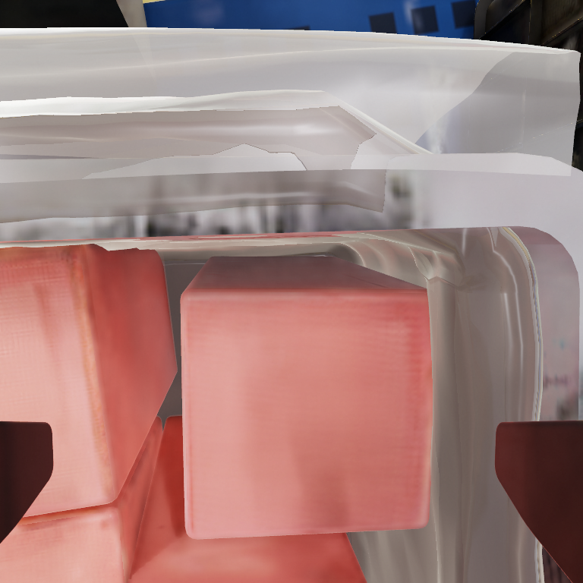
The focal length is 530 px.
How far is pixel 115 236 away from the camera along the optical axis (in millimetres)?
121

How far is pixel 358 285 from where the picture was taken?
190 mm

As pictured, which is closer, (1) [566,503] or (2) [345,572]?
(1) [566,503]

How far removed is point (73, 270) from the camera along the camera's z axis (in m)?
0.17

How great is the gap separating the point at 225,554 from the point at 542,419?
5.23 inches

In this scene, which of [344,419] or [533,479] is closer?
[533,479]

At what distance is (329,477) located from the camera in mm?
185

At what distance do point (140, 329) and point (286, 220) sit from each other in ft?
0.47

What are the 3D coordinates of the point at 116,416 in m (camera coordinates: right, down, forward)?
(-0.061, 0.044, 0.184)

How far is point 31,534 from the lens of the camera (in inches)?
7.46

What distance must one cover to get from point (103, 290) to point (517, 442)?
14.3cm

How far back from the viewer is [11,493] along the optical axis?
3.46 inches

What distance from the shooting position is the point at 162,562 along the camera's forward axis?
206 millimetres

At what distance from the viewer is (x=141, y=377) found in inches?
9.25

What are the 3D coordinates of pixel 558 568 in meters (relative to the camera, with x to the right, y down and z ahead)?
(0.076, 0.078, 0.150)

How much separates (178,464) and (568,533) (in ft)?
0.79

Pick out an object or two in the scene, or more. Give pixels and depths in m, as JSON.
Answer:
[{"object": "container", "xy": [429, 109], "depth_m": 0.127}, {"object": "pink block", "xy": [313, 423], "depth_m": 0.181}]

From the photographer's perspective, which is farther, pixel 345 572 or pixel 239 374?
pixel 345 572
